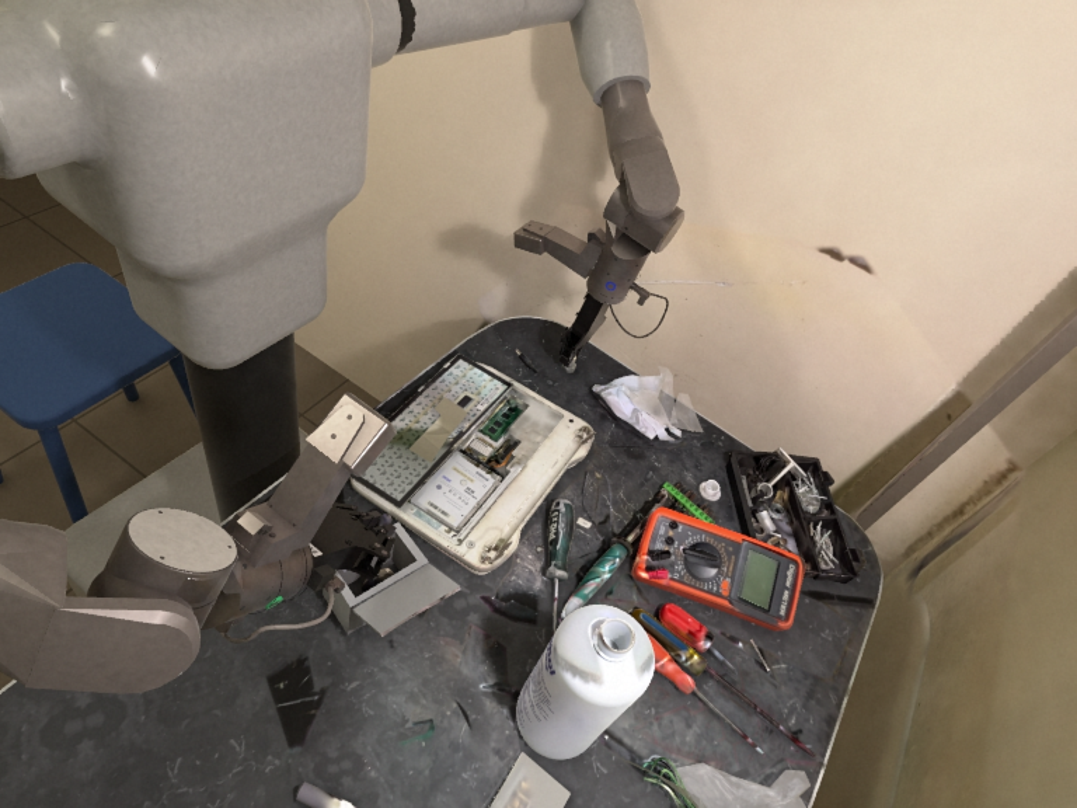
In the depth comparison of the flat patterned panel and the white alcohol bottle seen at (574,696), the closer one is the white alcohol bottle.
In the depth comparison of the green soldering iron and the clear plastic bag seen at (713,786), the closer one is the clear plastic bag.
In the depth comparison of the orange screwdriver seen at (689,685) and the crumpled white paper, the closer one is the orange screwdriver.
Lengthwise, the orange multimeter comes in at around 199 mm.
Edge to edge, the white alcohol bottle seen at (574,696) spans 84 mm.
